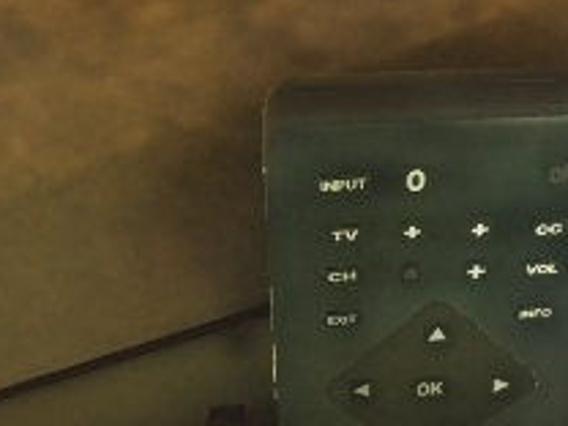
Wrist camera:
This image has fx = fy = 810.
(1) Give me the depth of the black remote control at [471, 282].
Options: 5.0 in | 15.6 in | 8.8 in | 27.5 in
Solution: 5.0 in
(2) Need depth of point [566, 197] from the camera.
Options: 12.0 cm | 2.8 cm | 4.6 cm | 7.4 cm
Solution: 12.0 cm
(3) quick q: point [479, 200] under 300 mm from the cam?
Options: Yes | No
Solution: Yes
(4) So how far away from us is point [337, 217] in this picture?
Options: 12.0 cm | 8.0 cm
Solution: 12.0 cm
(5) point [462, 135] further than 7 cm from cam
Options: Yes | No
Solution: Yes
